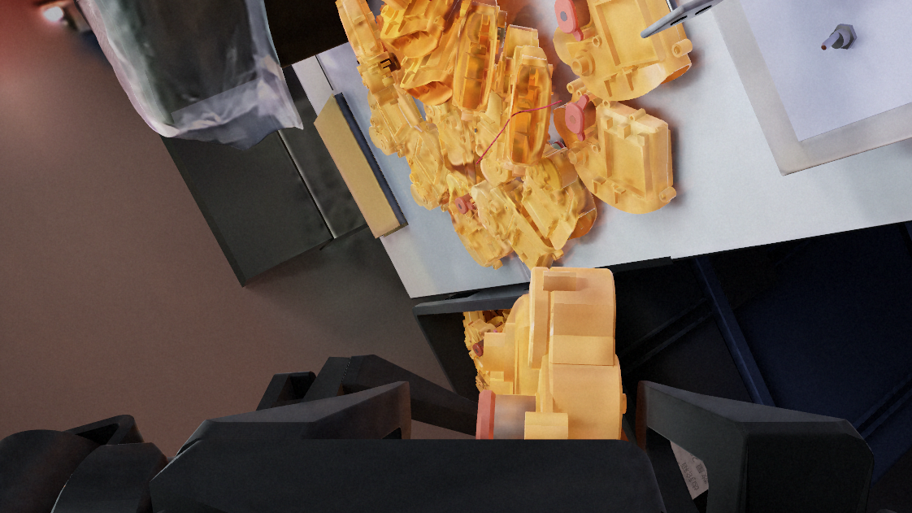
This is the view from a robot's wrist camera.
1. How far forward of the tool tip is pixel (423,23), along the tool axis?
42.7 cm.
2. Pixel (423,23) relative to the end effector axis, up/down, as seen from the wrist camera?
10.4 cm up.
3. how far left or right do the fingers have to go to be in line with pixel (423,23)
7.6 cm left.
